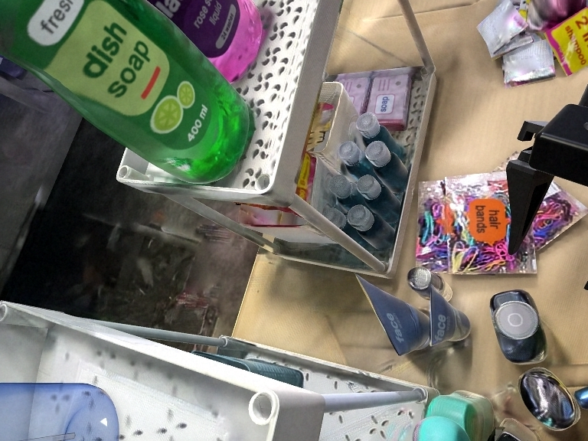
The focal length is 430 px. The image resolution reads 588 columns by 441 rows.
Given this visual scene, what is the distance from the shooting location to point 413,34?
1.603 ft

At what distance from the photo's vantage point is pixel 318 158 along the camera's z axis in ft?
1.607

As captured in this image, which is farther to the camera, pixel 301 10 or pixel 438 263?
pixel 438 263

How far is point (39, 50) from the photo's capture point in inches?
8.64

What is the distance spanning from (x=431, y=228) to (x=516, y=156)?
0.400 feet

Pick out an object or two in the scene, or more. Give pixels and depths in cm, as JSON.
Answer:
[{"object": "pink soap", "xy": [386, 106], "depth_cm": 57.1}, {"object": "dark perfume bottle", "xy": [519, 316], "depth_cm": 35.2}, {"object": "small navy tube", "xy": [452, 325], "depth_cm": 40.4}, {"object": "large navy tube", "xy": [411, 338], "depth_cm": 39.3}, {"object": "white shelf", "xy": [282, 70], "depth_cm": 35.4}]

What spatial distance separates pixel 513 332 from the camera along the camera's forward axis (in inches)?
13.78

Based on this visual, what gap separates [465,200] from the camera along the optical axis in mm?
479

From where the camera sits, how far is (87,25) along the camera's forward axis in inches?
8.90

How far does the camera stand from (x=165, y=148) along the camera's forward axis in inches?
11.55

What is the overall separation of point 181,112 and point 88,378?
20.3cm

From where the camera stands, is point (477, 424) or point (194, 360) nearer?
point (194, 360)

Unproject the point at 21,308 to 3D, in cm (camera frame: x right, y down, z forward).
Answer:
(-19.9, 6.4, 31.4)

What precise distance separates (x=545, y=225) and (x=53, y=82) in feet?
1.479

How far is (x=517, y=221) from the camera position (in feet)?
1.062

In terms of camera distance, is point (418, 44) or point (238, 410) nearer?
point (238, 410)

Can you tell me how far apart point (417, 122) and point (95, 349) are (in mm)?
450

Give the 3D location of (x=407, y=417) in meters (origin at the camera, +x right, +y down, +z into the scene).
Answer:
(0.117, 0.204, 0.445)
